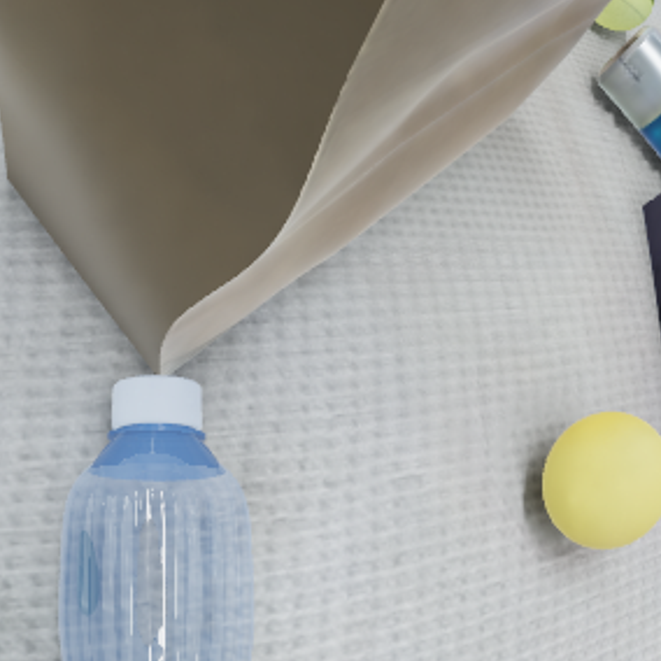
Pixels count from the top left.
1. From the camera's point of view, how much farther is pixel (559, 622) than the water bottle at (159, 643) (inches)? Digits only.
5.0
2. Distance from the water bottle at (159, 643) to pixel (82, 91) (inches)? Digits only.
5.9
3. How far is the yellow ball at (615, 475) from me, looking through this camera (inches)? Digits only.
10.3
